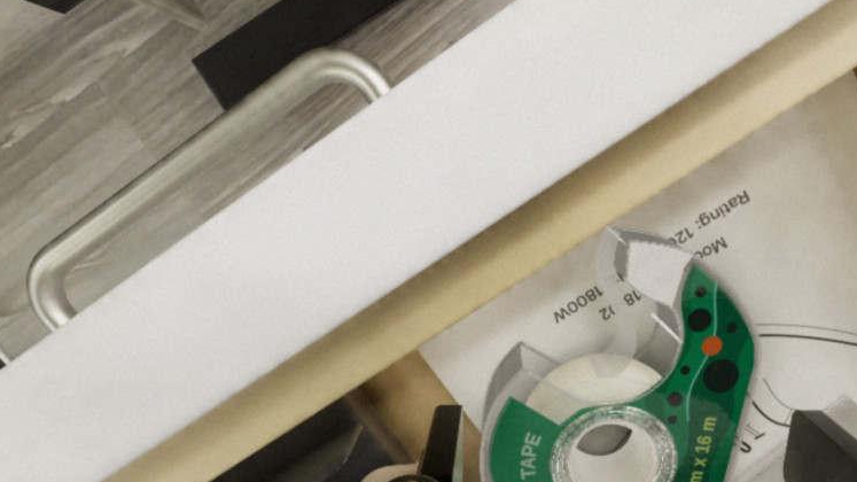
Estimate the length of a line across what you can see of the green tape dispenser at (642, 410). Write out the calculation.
Actual span: about 7.2 cm
Opposite edges: (516, 343), (737, 460)
Span in the image = sqrt((737 - 516)^2 + (460 - 343)^2) = 250 px
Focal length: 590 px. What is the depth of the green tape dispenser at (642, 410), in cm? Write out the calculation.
Distance = focal length * actual span / span in the image = 590 * 7.2 / 250 = 17.0 cm
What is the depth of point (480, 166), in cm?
6.9
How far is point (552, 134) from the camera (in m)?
0.068
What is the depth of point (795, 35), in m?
0.085
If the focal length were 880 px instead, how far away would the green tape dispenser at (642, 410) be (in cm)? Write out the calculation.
Distance = focal length * actual span / span in the image = 880 * 7.2 / 250 = 25.3 cm
